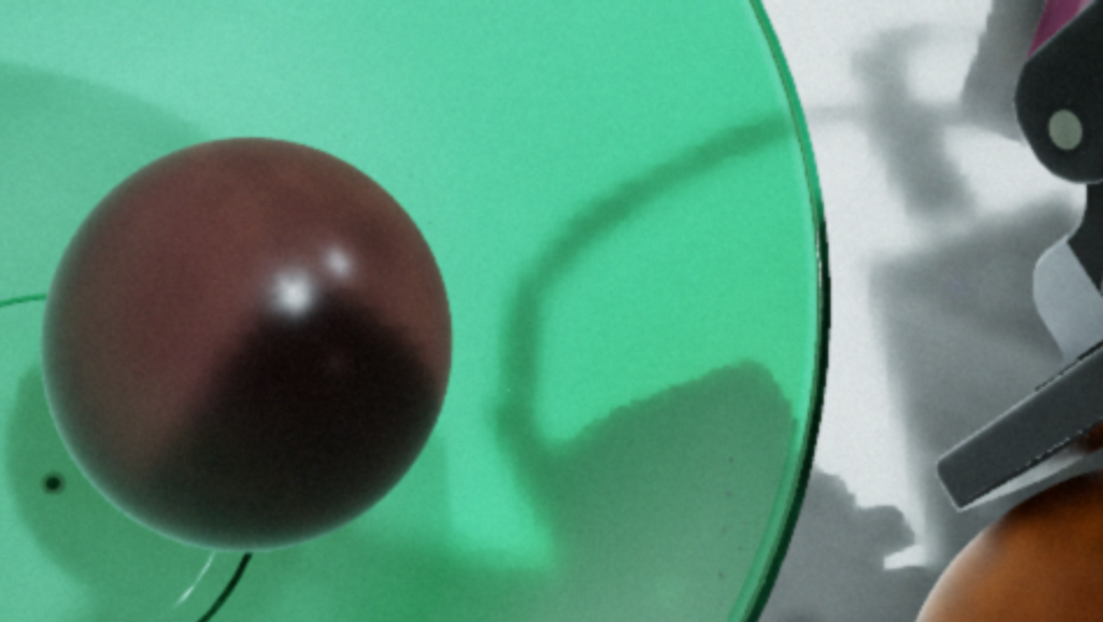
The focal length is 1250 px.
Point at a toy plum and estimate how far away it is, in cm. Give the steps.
Position in the image: (261, 320)
Edges: (39, 344), (453, 344)
Apparent span = 453 − 39 = 414 px
Physical span ≈ 4.9 cm
Depth = focal length × physical span ÷ apparent span = 1250 × 4.9 ÷ 414 = 14.8 cm
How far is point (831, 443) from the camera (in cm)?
19.8
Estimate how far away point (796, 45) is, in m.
0.226
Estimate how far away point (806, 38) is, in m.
0.227
